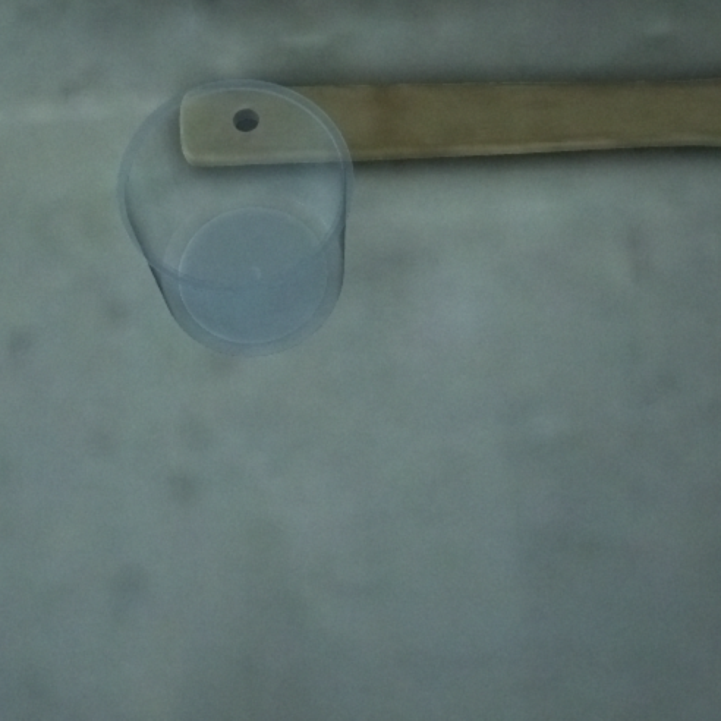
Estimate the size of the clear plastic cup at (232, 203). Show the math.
True size ~ 8.5 cm
Edges: (215, 349), (248, 79)
Size in pixels = sqrt((248 - 215)**2 + (349 - 79)**2) = 272 px
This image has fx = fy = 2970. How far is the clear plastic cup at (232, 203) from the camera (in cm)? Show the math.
Distance = focal length * true size / size in pixels = 2970 * 8.5 / 272 = 92.8 cm
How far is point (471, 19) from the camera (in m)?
0.956
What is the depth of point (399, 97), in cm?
93.7
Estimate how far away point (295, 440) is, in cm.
89.6
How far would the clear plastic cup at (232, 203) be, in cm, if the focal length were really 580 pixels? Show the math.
Distance = focal length * true size / size in pixels = 580 * 8.5 / 272 = 18.1 cm
